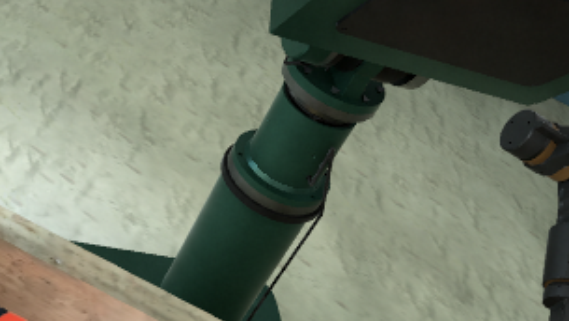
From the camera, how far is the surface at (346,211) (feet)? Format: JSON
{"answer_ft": 7.6}
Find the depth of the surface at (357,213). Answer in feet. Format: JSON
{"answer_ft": 7.7}
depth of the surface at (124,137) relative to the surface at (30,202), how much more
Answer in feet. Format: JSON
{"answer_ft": 1.1}
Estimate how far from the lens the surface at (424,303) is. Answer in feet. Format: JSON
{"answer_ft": 7.1}
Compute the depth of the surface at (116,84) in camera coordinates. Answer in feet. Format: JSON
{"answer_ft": 7.5}
